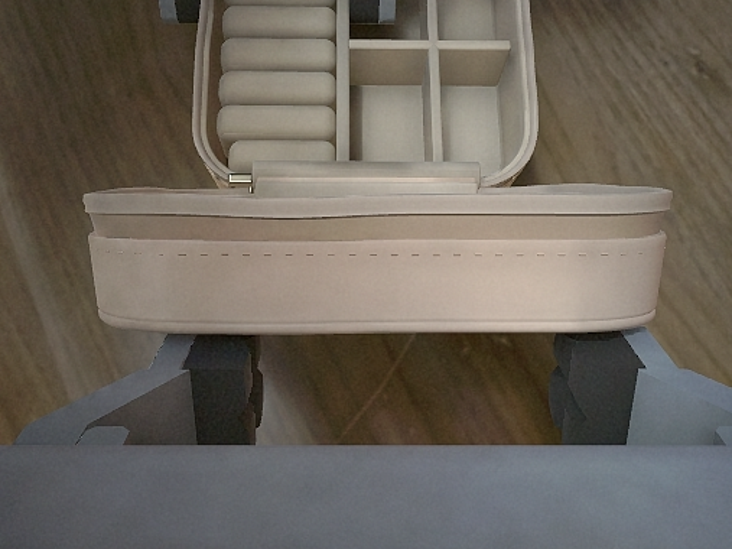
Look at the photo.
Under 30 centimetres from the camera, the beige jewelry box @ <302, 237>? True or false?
true
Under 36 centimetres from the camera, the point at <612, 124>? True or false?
true
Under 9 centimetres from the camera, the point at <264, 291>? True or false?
false
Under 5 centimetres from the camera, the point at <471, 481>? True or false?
false
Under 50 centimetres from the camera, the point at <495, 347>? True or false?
true
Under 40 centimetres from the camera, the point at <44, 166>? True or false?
true
